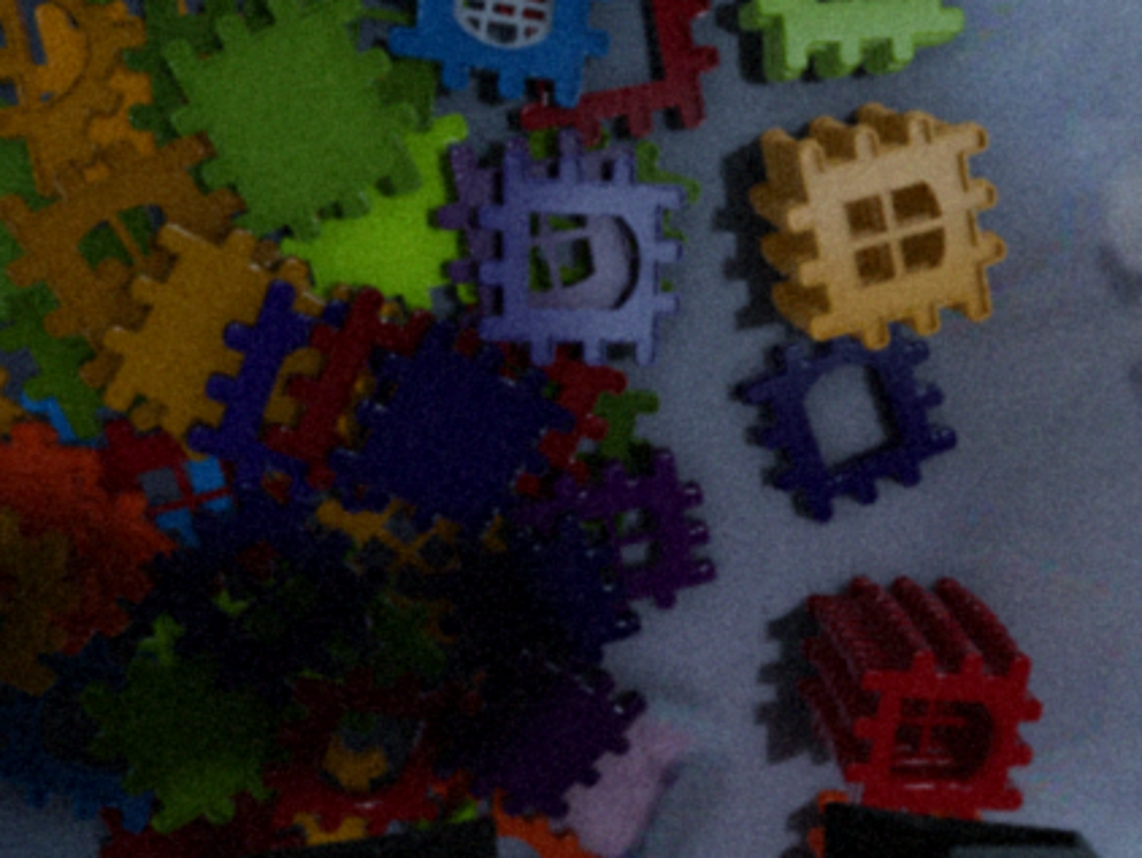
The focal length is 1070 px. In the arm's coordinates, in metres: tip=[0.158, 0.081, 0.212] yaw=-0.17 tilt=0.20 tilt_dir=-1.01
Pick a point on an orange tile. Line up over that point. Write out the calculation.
Orange tile: pixel (63, 483)
Going straight down, the gripper lands at: (609, 609)
Offset right in the image ≈ -0.142 m
Offset up in the image ≈ 0.046 m
Image right, in the arm's axes = (cos(yaw), sin(yaw)) = (cos(-0.17), sin(-0.17)) = (0.986, -0.169)
Image up, in the arm's axes = (-sin(yaw), cos(yaw)) = (0.169, 0.986)
Move = offset right * image right + offset up * image up = -0.142 * (0.986, -0.169) + 0.046 * (0.169, 0.986) = (-0.132, 0.069) m
Target = tip + move = (0.158, 0.081) + (-0.132, 0.069) = (0.026, 0.150) m
Length of the move = sqrt((-0.132)^2 + 0.069^2) = 0.149 m
Lined up already (within 0.02 m)? 0.149 >= 0.02, so no
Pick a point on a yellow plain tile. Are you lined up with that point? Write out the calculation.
Yellow plain tile: pixel (152, 358)
Going straight down, the gripper lands at: (609, 609)
Offset right in the image ≈ -0.113 m
Offset up in the image ≈ 0.080 m
Image right, in the arm's axes = (cos(yaw), sin(yaw)) = (cos(-0.17), sin(-0.17)) = (0.986, -0.169)
Image up, in the arm's axes = (-sin(yaw), cos(yaw)) = (0.169, 0.986)
Move = offset right * image right + offset up * image up = -0.113 * (0.986, -0.169) + 0.080 * (0.169, 0.986) = (-0.098, 0.098) m
Target = tip + move = (0.158, 0.081) + (-0.098, 0.098) = (0.060, 0.179) m
Length of the move = sqrt((-0.098)^2 + 0.098^2) = 0.139 m
Lined up (within 0.02 m)? 0.139 >= 0.02, so no
